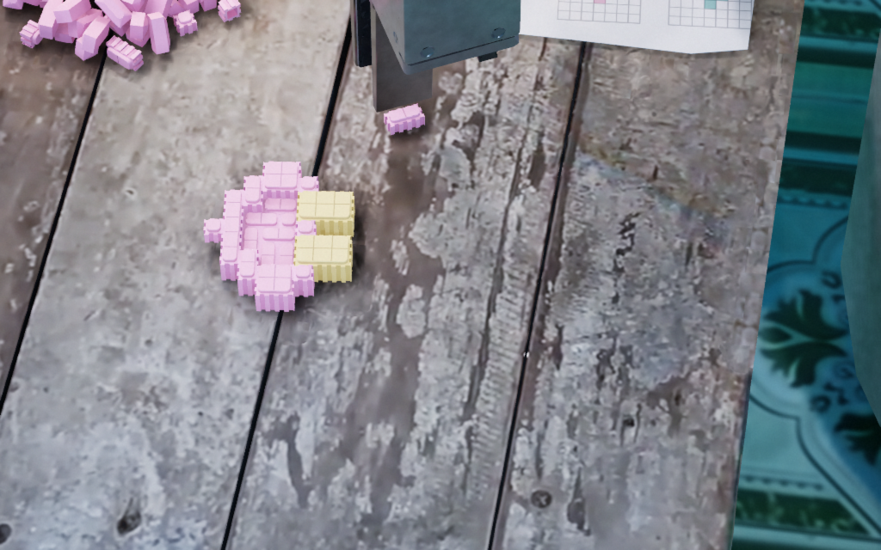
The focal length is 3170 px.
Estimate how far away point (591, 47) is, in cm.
130.8
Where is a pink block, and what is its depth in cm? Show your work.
Pixel: (125, 57)
Edge pixels: (106, 43), (142, 65)
Size in the image = √((142 − 106)² + (65 − 43)²) = 42 px
Physical size ≈ 1.7 cm
Depth = focal length × physical size / size in the image = 3170 × 1.7 / 42 = 128.3 cm
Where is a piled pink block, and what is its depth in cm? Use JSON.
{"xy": [75, 10], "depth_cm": 129.7}
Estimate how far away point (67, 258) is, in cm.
124.6
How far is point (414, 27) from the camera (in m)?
1.11
